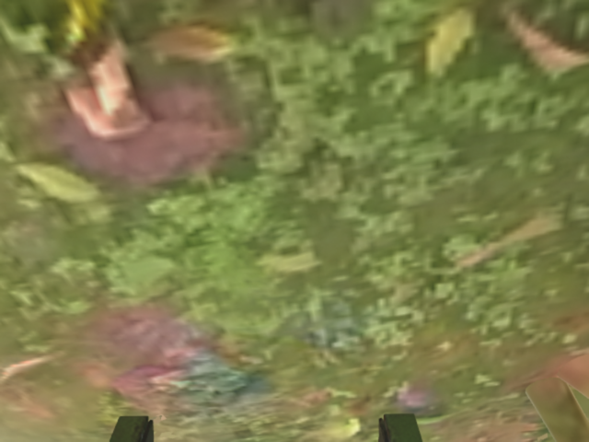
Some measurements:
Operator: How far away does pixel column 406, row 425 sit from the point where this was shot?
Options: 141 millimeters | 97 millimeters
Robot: 141 millimeters
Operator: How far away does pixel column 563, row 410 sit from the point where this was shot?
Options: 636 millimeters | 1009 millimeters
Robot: 636 millimeters
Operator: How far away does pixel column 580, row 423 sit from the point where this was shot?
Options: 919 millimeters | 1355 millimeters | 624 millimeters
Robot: 624 millimeters
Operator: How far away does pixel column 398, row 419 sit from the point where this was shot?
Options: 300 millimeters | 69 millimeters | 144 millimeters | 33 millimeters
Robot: 144 millimeters
